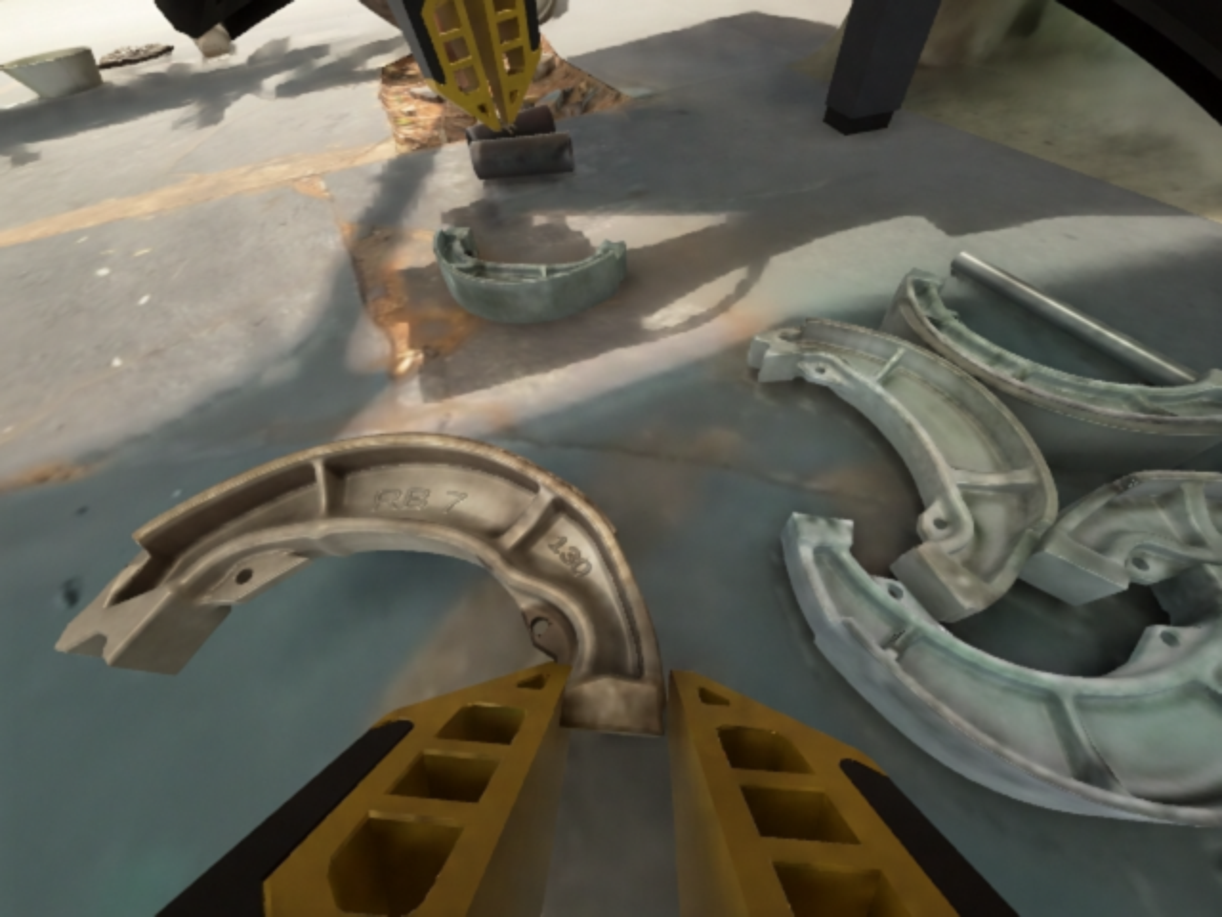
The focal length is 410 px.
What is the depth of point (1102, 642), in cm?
12.0
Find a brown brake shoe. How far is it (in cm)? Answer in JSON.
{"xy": [531, 535], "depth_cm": 10.0}
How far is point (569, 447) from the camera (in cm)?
17.9
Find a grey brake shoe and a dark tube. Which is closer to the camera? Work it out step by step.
Grey brake shoe: at (972, 474), depth: about 13.4 cm
Dark tube: at (552, 151), depth: about 32.6 cm
Compare the depths: 13.4 < 32.6
Closer to the camera: grey brake shoe
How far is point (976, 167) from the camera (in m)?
0.292
